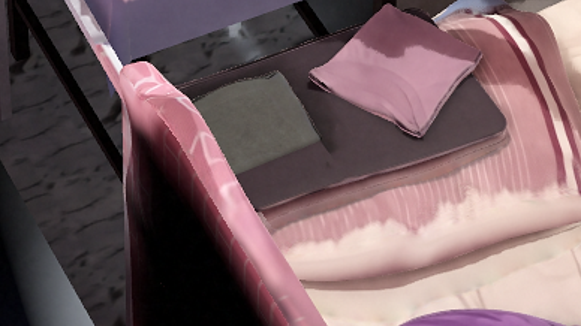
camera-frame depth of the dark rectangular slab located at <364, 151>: 14.3 feet.
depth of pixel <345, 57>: 14.7 feet.
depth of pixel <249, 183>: 14.1 feet.
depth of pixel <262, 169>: 14.2 feet.
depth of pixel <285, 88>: 14.6 feet.
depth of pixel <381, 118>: 14.5 feet.
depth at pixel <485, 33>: 15.0 feet.
